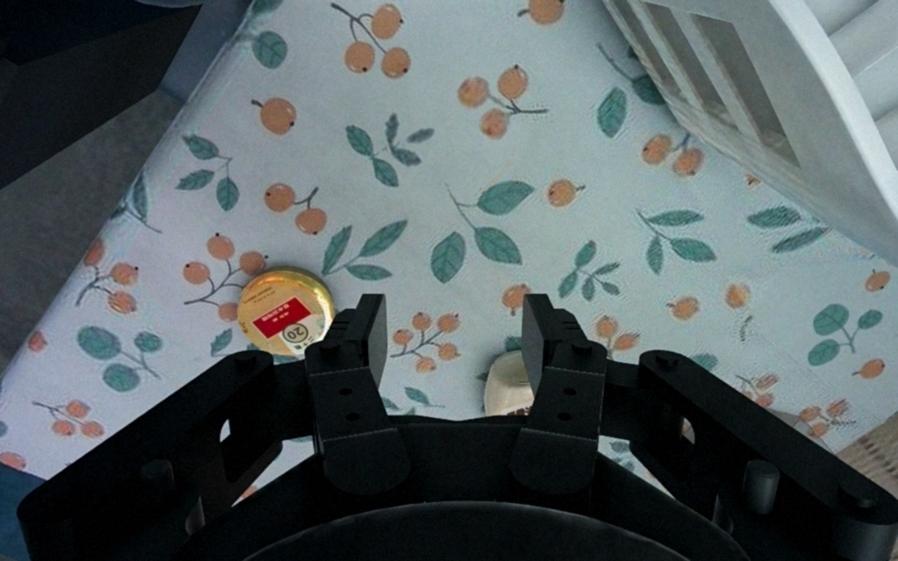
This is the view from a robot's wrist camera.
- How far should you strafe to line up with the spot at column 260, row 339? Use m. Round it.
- left by 0.16 metres
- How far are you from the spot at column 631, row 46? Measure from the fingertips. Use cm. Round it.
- 31 centimetres
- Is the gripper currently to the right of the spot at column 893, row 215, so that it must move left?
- no
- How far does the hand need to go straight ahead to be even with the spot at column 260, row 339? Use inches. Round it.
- 11 inches
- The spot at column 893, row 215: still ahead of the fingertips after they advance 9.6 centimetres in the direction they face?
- no
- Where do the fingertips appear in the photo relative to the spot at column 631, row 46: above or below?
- below
